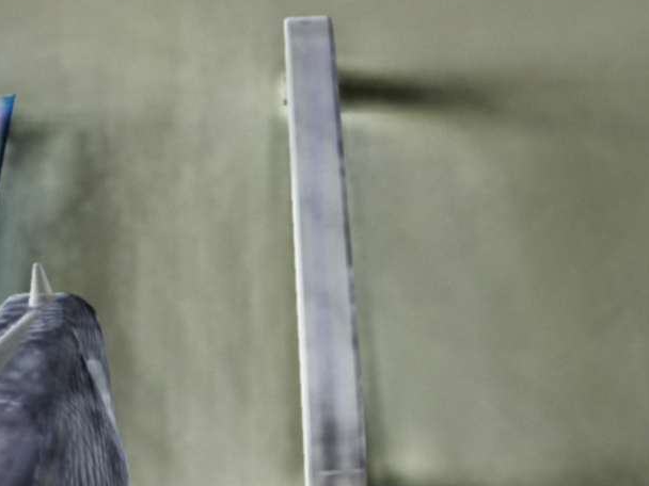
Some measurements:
<question>need distance the point at column 234, row 70 to the point at column 275, row 324
Options: 6.0 centimetres | 3.2 centimetres</question>
<answer>6.0 centimetres</answer>
<question>Where along the depth axis is the point at column 599, row 338, counting from the camera?
Options: 4.1 centimetres | 33.6 centimetres | 8.3 centimetres | 16.7 centimetres</question>
<answer>16.7 centimetres</answer>
<question>What's the camera's distance to the point at column 275, row 324?
Options: 5.6 centimetres | 9.7 centimetres | 16.8 centimetres | 3.2 centimetres</question>
<answer>16.8 centimetres</answer>
<question>is the point at column 234, row 70 closer than 39 centimetres to the camera
Options: No | Yes</question>
<answer>Yes</answer>
